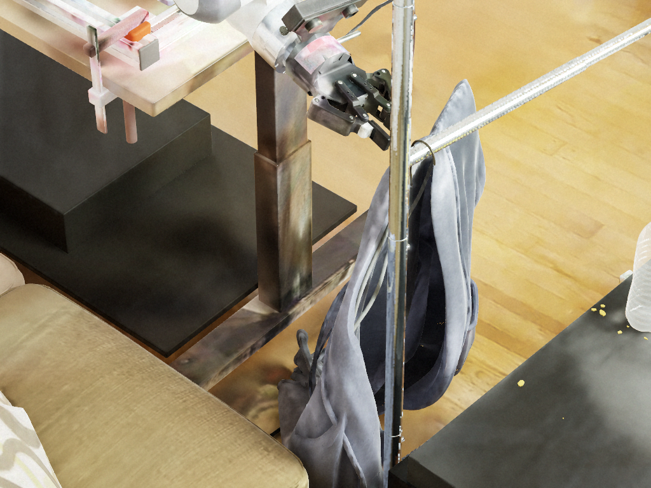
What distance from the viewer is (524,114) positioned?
3.860 m

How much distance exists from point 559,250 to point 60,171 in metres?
0.902

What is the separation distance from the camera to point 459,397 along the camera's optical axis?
10.805 ft

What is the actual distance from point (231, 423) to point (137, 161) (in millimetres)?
907

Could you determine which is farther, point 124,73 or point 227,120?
point 227,120

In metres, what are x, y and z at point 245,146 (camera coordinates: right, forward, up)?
(-0.144, 3.576, 0.176)

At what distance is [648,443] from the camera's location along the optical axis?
260.8cm

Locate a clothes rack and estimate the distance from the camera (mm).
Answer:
(404, 53), 2274 mm

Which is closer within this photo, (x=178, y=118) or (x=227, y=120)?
(x=178, y=118)

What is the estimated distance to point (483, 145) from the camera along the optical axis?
3.787 meters

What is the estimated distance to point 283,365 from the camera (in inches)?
131.87

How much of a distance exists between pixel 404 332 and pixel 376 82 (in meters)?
0.333

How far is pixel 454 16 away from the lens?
410.4cm

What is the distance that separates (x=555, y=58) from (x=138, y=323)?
119.3cm

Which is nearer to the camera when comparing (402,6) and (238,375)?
(402,6)

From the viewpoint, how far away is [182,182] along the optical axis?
3.500 meters

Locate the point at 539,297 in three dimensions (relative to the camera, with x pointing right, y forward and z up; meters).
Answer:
(0.375, 3.473, -0.094)

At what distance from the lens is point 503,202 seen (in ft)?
12.019
